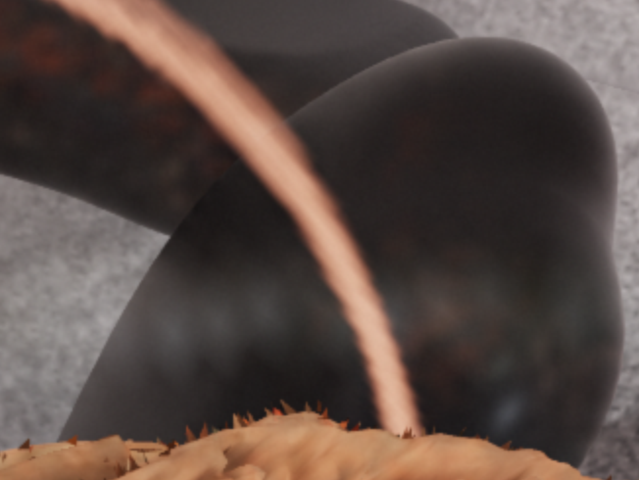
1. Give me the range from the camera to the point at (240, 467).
12.6 cm
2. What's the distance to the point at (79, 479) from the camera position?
12.3 cm
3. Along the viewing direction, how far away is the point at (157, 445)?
12.9 cm
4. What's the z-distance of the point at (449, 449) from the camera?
12.8 cm
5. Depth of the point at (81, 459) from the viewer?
12.3 cm
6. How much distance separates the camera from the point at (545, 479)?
12.0 cm
